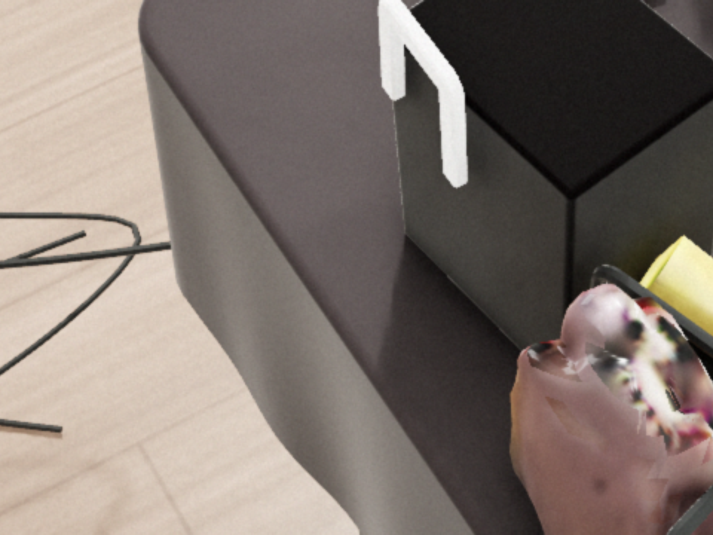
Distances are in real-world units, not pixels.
line length the spot at (167,529) to the spot at (214,403):
0.13 metres.
the spot at (214,403) depth value:
1.67 metres.
distant one of the spot at (124,299), the spot at (516,300):
The spot at (124,299).
spatial distance the spot at (92,352) to the spot at (124,299):
0.06 metres.
distance camera to the spot at (131,531):
1.60 metres.
estimated 3D distance, the spot at (516,300) to the spot at (131,531):
0.90 metres.
